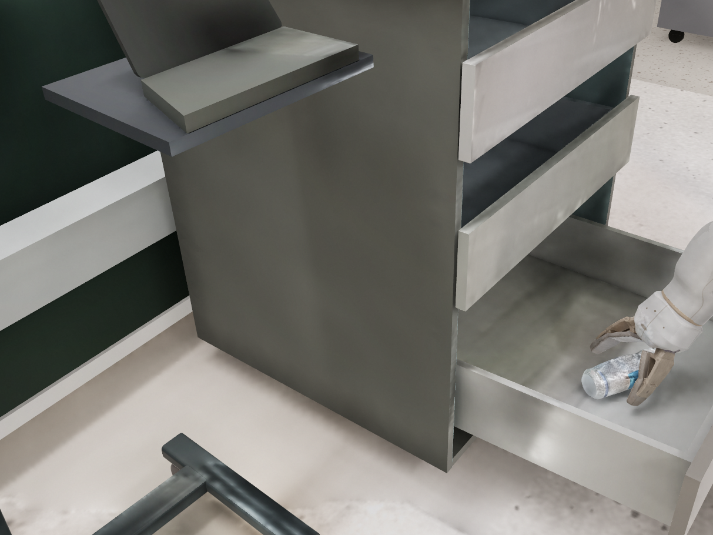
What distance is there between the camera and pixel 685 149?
235.8 cm

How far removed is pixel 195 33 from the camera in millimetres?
807

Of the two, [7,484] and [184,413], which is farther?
[184,413]

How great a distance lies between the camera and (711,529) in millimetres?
1231

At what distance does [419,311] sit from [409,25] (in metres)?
0.412

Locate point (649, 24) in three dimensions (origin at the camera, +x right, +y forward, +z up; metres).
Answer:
(0.486, 1.275, 0.403)

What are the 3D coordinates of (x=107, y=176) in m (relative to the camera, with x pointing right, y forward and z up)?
(-0.462, 1.439, 0.170)

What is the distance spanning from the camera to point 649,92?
2747 millimetres

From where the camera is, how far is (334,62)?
79.8cm

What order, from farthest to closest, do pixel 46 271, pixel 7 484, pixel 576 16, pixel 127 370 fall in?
pixel 127 370 > pixel 7 484 > pixel 46 271 > pixel 576 16

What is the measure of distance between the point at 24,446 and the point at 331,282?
0.696 meters

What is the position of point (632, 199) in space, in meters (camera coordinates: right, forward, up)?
(0.758, 2.114, 0.187)

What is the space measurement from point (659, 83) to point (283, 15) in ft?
7.204

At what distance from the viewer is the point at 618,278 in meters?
1.507

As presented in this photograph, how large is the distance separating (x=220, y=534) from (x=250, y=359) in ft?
1.124

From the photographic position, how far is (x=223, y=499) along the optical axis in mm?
1225

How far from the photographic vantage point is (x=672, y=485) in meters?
1.031

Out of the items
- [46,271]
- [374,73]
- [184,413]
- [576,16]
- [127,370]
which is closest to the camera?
[374,73]

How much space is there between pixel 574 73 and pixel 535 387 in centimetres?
51.6

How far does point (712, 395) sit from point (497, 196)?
0.480 metres

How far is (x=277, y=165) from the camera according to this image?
1.164 meters

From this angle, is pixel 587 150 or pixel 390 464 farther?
pixel 390 464
